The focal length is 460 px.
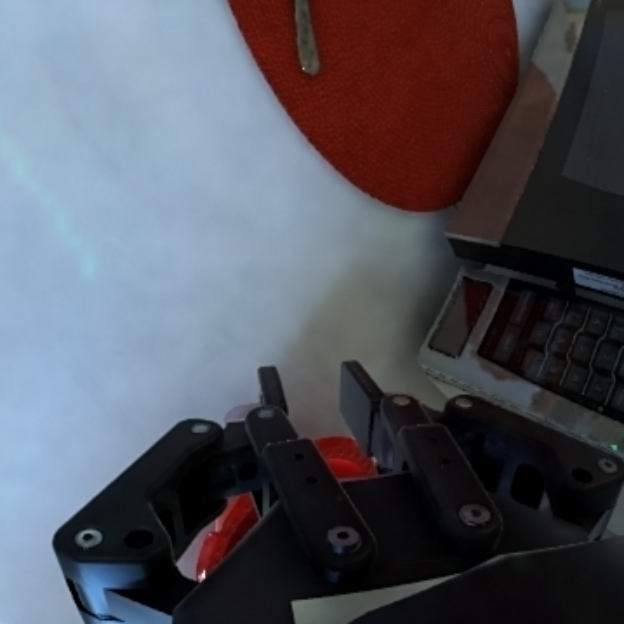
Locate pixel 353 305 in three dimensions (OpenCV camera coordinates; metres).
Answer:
(0.029, -0.005, 0.319)

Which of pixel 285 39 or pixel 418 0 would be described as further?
pixel 418 0

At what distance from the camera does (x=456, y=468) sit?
9.0 cm

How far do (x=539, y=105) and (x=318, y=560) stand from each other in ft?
1.372

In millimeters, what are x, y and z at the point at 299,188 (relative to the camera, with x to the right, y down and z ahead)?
(-6, -73, 264)

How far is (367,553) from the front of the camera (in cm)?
6.7

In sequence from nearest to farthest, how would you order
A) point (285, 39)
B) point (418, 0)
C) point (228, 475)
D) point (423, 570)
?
1. point (423, 570)
2. point (228, 475)
3. point (285, 39)
4. point (418, 0)

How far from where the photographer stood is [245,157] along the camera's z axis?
0.235 meters

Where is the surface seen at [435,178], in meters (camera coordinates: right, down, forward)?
(0.100, -0.105, 0.344)

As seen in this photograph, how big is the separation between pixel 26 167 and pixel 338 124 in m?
0.182

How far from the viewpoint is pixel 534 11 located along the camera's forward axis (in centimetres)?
43.0

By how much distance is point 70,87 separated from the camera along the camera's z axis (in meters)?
0.166

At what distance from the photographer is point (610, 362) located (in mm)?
249

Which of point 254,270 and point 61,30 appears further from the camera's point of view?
point 254,270

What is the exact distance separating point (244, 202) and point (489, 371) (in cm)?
19.6

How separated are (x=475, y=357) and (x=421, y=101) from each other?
190 mm

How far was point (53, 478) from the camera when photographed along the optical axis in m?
0.202

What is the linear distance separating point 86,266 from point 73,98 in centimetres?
8.0

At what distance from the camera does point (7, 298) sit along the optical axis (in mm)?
170

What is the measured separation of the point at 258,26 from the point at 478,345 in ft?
0.817

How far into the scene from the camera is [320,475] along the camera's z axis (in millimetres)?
88

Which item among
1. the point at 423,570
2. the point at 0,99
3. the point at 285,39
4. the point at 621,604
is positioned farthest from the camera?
the point at 285,39

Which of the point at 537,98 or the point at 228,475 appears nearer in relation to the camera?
the point at 228,475
